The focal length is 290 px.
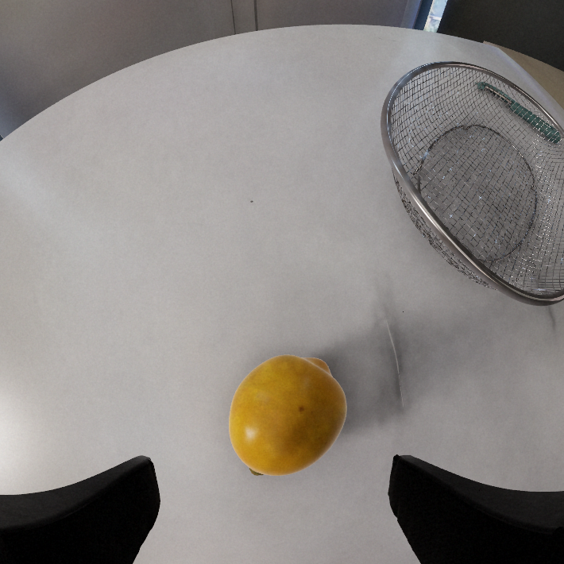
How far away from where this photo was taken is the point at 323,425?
0.112 metres

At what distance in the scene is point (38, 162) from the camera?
239 mm

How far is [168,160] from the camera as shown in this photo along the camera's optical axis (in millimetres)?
228

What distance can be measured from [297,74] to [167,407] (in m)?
0.356

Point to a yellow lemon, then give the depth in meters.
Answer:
(276, 417), 0.111 meters

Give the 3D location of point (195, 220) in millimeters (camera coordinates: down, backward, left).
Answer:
(-47, -206, 65)

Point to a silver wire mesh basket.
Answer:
(472,264)

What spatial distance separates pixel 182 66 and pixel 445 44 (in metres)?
0.480

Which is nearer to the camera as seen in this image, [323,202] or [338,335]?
[338,335]

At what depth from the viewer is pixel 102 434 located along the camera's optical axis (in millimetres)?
153

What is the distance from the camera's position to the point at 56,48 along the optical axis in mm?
404

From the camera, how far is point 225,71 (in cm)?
27.9

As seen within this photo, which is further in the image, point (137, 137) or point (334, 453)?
point (137, 137)

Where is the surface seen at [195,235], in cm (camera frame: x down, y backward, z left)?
(-3.4, -20.2, 6.3)

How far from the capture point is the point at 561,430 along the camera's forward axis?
0.147 m

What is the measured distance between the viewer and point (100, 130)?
0.249m

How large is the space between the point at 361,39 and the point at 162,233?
42.2 centimetres

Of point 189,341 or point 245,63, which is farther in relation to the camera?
point 245,63

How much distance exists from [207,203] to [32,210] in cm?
20.7
